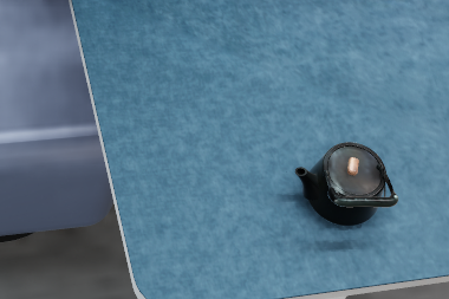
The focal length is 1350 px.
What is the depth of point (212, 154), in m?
1.605
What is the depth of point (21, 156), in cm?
194.6
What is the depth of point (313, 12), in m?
1.753
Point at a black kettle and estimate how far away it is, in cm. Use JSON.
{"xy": [337, 203], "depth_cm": 152.0}
